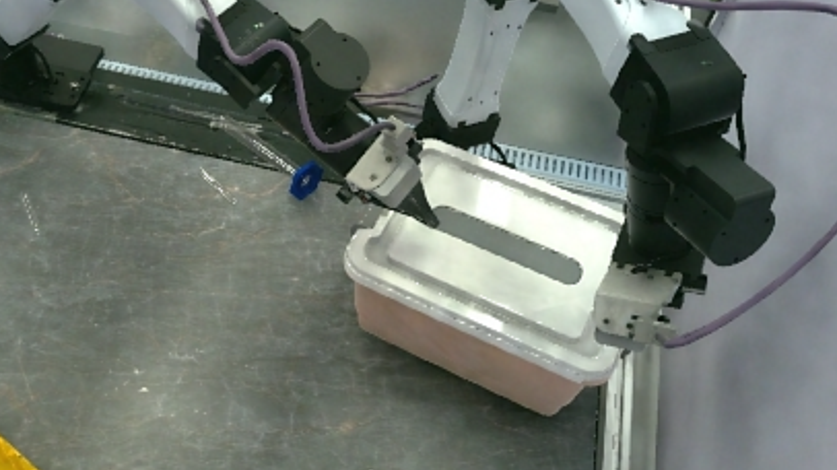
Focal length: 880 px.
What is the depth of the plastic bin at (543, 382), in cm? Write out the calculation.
Physical size ≈ 24.9 cm
Edges: (356, 313), (577, 395)
Apparent size = √((577 - 356)² + (395 - 313)²) = 236 px
Distance from the camera = focal length · physical size / apparent size = 880 · 24.9 / 236 = 92.8 cm
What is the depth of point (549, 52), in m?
1.334
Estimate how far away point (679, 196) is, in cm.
67.2
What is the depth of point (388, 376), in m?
1.003
